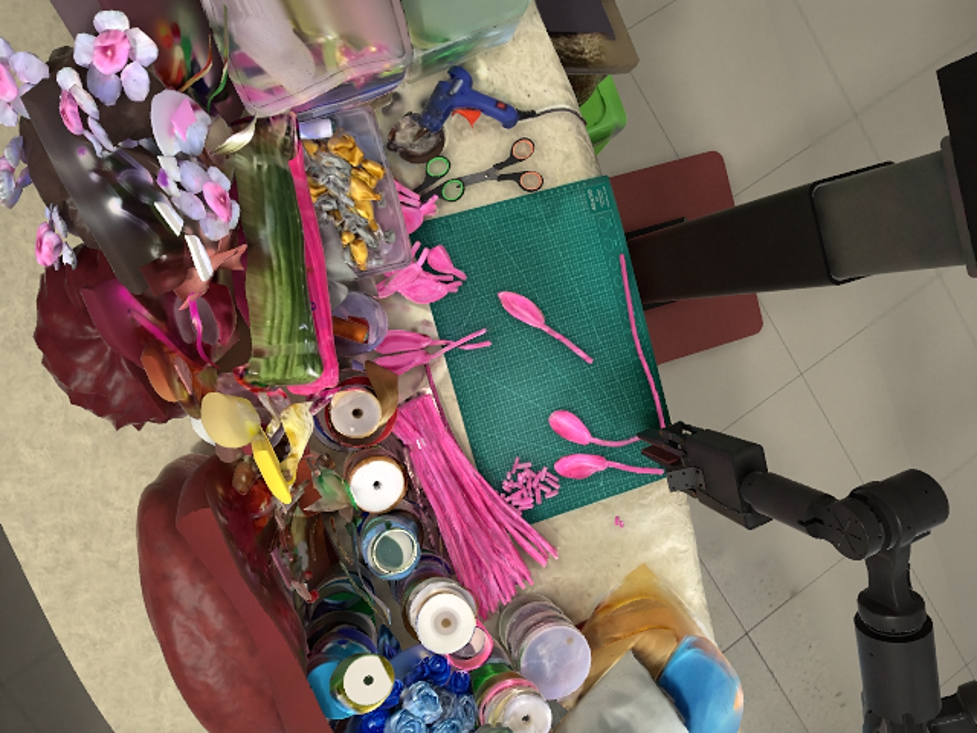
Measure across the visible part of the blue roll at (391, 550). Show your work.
Actual span ≈ 7.7 cm
Edge pixels: (365, 524), (412, 570)
Apparent span = √((412 - 365)² + (570 - 524)²) = 66 px
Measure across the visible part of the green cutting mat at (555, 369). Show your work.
Actual span ≈ 44.8 cm
Edge pixels: (507, 200), (593, 502)
Apparent span = √((593 - 507)² + (502 - 200)²) = 314 px
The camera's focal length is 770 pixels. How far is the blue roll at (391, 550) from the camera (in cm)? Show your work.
Distance = focal length · actual span / apparent span = 770 · 7.7 / 66 = 89.8 cm
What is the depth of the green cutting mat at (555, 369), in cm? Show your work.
Distance = focal length · actual span / apparent span = 770 · 44.8 / 314 = 109.9 cm
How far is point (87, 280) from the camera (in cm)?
74.7
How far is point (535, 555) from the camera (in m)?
1.060
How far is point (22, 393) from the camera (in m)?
0.960
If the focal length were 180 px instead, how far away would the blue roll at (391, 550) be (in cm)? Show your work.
Distance = focal length · actual span / apparent span = 180 · 7.7 / 66 = 21.0 cm
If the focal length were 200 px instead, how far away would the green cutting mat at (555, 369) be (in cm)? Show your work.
Distance = focal length · actual span / apparent span = 200 · 44.8 / 314 = 28.5 cm
